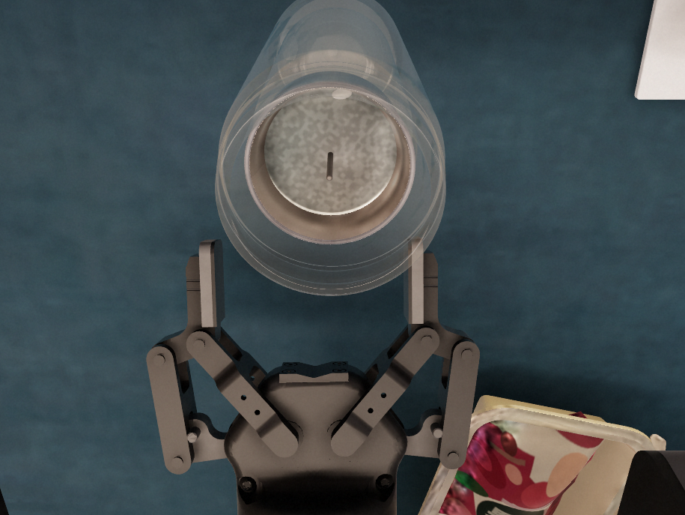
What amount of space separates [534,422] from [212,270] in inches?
8.91

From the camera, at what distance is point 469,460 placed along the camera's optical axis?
450 millimetres

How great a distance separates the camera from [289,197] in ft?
0.704

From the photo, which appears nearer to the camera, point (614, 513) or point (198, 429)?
point (198, 429)

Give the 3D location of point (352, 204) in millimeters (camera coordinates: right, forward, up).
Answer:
(3, 216, 17)

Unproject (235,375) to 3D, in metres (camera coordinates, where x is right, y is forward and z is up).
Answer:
(-0.047, 0.291, -0.052)

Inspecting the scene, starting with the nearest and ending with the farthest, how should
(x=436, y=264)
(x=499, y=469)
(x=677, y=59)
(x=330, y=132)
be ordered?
(x=330, y=132) < (x=436, y=264) < (x=677, y=59) < (x=499, y=469)

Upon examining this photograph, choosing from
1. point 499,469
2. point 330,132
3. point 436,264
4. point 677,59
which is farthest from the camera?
point 499,469

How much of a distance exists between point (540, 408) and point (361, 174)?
0.286 metres

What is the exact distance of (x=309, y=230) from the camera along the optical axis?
21.0 cm

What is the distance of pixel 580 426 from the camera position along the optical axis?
40.0 cm

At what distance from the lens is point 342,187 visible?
213 mm

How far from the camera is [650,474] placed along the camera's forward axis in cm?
8.3

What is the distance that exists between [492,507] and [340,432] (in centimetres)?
21.4

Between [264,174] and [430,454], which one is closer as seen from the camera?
[264,174]

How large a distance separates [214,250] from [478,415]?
0.649 ft

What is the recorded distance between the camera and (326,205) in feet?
0.708

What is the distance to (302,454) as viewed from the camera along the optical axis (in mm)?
301

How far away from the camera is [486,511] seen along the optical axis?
0.458 m

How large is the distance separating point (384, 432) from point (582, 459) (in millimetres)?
196

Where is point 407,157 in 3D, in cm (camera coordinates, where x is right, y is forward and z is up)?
(1.9, 19.8, 3.0)

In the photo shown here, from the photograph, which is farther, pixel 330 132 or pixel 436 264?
pixel 436 264

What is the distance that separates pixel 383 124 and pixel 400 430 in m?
0.157
